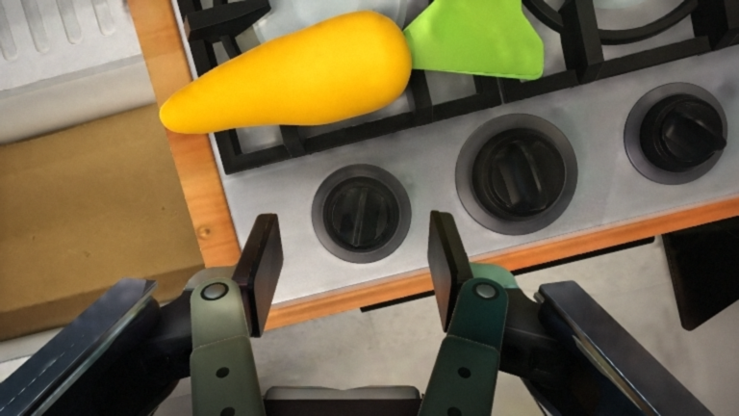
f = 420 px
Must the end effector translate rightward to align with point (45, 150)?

no

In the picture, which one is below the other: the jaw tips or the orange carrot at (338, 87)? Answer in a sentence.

In the picture, the jaw tips are below the orange carrot at (338, 87).

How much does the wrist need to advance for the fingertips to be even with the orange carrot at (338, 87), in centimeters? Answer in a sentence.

For the fingertips to be even with the orange carrot at (338, 87), the arm must advance 3.7 centimeters.

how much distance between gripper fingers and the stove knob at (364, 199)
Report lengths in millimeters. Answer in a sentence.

The straight-line distance between the gripper tips and the stove knob at (364, 199) is 39 millimeters.

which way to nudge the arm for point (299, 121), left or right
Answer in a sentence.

Relative to the end effector, point (299, 121) falls on the left.

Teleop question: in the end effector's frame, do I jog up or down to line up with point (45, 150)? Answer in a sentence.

For pointing at point (45, 150), the required vertical shift in the tool frame is down.

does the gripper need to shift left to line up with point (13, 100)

yes

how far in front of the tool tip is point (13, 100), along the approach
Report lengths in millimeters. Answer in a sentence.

Only counting the approach direction, point (13, 100) is forward of the fingertip plane by 122 millimeters.

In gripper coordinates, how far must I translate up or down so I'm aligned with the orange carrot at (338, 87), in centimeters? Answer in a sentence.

The TCP, moving up or down in the gripper's frame to center on the orange carrot at (338, 87), needs to go 4.4 centimeters up.

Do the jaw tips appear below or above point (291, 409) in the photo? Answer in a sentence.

The jaw tips appear above point (291, 409) in the photo.

